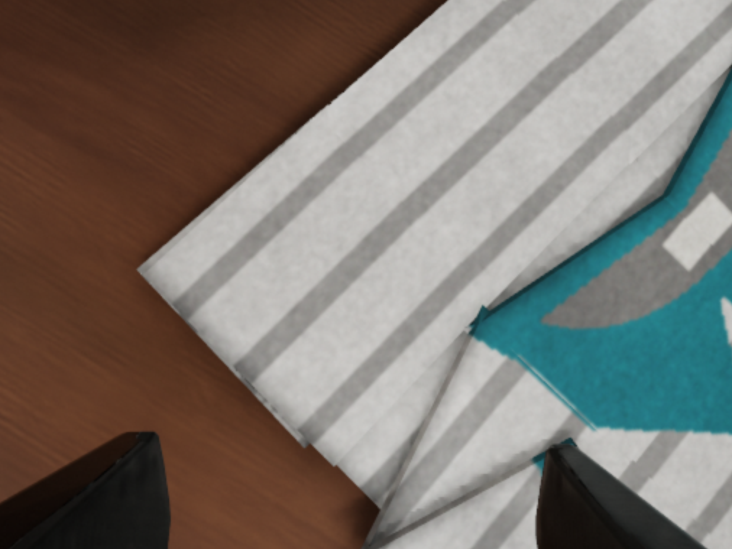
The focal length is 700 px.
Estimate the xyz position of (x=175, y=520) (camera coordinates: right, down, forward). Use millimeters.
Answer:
(-56, 73, 206)

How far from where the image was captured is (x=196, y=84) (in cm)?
22.2

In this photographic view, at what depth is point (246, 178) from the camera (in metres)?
0.217

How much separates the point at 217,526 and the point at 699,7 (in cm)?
23.1

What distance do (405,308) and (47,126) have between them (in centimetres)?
12.3

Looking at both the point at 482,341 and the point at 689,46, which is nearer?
the point at 482,341

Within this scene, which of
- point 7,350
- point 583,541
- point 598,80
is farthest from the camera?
point 598,80

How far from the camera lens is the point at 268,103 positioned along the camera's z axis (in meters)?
0.224

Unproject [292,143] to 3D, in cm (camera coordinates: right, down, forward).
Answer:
(-2.3, -4.0, 21.5)

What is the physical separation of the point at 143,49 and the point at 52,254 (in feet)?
0.231

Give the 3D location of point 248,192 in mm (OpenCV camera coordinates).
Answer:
(-36, -25, 211)

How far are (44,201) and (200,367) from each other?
6.9 centimetres

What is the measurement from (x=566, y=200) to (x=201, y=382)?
12.8 centimetres

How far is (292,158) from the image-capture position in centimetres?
21.3

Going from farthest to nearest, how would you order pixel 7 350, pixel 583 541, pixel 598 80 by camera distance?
pixel 598 80 > pixel 7 350 > pixel 583 541

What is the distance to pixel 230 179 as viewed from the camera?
220 millimetres

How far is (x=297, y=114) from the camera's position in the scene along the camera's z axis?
0.225 m

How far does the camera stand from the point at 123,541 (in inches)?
2.64

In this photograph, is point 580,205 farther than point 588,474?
Yes

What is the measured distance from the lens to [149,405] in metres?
0.209

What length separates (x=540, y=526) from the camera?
0.274ft

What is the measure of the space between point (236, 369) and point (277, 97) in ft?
0.287
